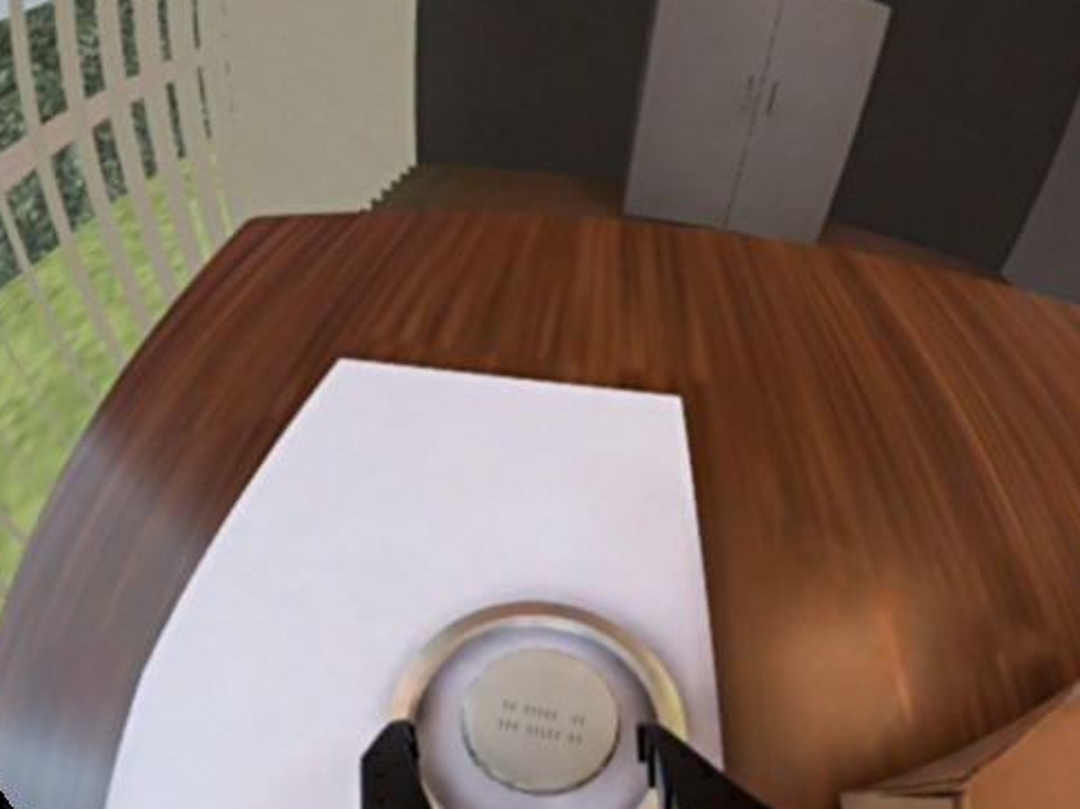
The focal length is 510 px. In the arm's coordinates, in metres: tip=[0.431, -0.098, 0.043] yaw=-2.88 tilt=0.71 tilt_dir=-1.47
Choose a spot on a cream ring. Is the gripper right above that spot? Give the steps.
Cream ring: pixel (603, 627)
Spot straight below the gripper: (575, 741)
Offset right in the image ≈ 0.008 m
Offset up in the image ≈ 0.038 m
Image right, in the arm's axes = (cos(yaw), sin(yaw)) = (cos(-2.88), sin(-2.88)) = (-0.966, -0.259)
Image up, in the arm's axes = (-sin(yaw), cos(yaw)) = (0.259, -0.966)
Move = offset right × image right + offset up × image up = 0.008 × (-0.966, -0.259) + 0.038 × (0.259, -0.966) = (0.002, -0.039) m
Target = tip + move = (0.431, -0.098) + (0.002, -0.039) = (0.433, -0.137) m
Distance to move = √(0.002² + (-0.039)²) = 0.039 m
Lined up (within 0.02 m)? 0.039 ≥ 0.02, so no
